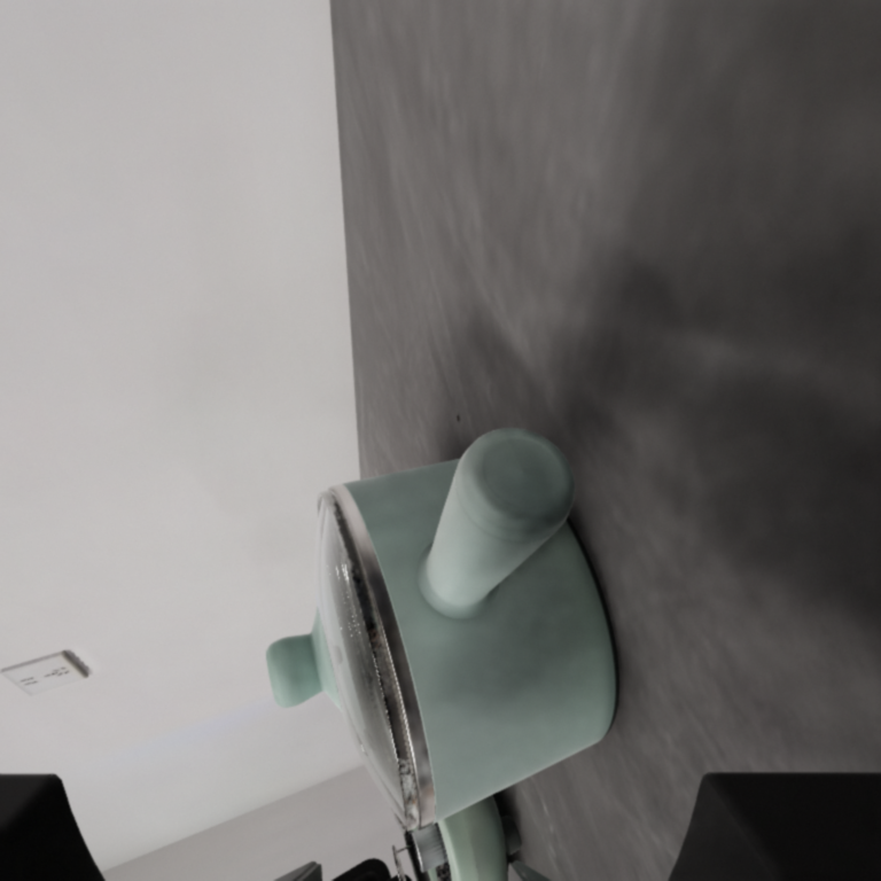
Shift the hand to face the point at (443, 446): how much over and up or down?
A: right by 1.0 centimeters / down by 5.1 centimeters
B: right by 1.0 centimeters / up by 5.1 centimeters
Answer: B
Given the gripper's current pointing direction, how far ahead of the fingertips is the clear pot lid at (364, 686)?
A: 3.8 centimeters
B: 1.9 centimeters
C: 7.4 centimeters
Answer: C
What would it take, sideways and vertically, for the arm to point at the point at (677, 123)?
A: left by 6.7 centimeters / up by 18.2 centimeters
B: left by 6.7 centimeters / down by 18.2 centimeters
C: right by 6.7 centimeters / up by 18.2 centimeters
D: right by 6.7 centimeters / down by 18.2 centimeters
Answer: C
